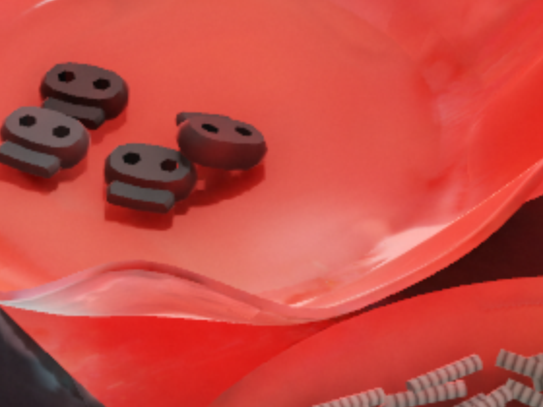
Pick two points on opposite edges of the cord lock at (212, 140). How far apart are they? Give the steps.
Real span ≈ 2.2 cm
Edges: (174, 136), (267, 147)
Apparent span = √((267 − 174)² + (147 − 136)²) = 94 px
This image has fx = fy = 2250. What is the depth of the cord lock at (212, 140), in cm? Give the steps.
Depth = focal length × real span / apparent span = 2250 × 2.2 / 94 = 52.7 cm
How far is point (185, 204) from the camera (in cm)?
52.0
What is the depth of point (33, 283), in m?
0.491
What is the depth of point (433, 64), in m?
0.548
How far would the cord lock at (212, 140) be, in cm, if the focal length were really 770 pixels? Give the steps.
Depth = focal length × real span / apparent span = 770 × 2.2 / 94 = 18.0 cm
